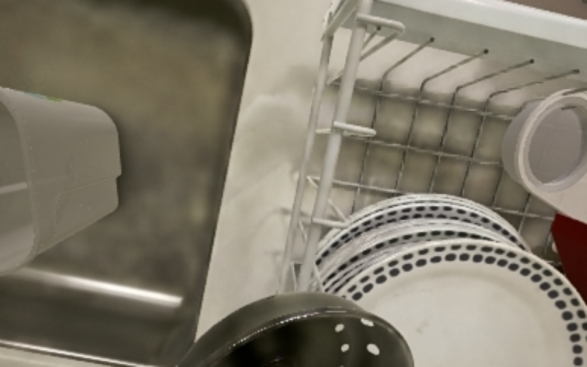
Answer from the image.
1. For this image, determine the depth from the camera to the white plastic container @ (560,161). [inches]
It's about 14 inches away.
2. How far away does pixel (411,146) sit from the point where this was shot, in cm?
Depth: 36 centimetres.
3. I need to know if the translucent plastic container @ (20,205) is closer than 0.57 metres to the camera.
Yes.
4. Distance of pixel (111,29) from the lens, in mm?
That's 461 millimetres.
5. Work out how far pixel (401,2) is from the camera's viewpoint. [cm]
Roughly 20 centimetres.
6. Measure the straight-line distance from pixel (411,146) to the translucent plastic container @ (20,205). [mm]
I'd say 425 millimetres.
